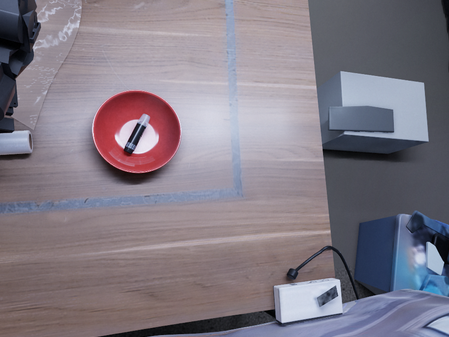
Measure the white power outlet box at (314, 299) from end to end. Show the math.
Actual size ≈ 14.6 cm
Edge pixels: (274, 305), (341, 296)
Size in pixels = sqrt((341 - 274)^2 + (305 - 296)^2) = 68 px
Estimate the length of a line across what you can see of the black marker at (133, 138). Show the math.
Actual size ≈ 6.3 cm
Edge pixels: (127, 152), (141, 124)
Size in pixels = sqrt((141 - 127)^2 + (152 - 124)^2) = 31 px
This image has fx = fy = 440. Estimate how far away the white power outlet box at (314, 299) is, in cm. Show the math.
Depth = focal length * actual size / size in pixels = 440 * 14.6 / 68 = 94.5 cm
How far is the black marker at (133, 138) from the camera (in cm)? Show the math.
Depth = focal length * actual size / size in pixels = 440 * 6.3 / 31 = 89.4 cm
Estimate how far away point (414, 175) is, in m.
2.124
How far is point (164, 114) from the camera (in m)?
0.888
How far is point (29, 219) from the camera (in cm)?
80.7
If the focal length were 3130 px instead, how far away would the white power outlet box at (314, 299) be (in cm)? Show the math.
Depth = focal length * actual size / size in pixels = 3130 * 14.6 / 68 = 672.0 cm
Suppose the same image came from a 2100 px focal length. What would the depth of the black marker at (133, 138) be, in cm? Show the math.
Depth = focal length * actual size / size in pixels = 2100 * 6.3 / 31 = 426.8 cm
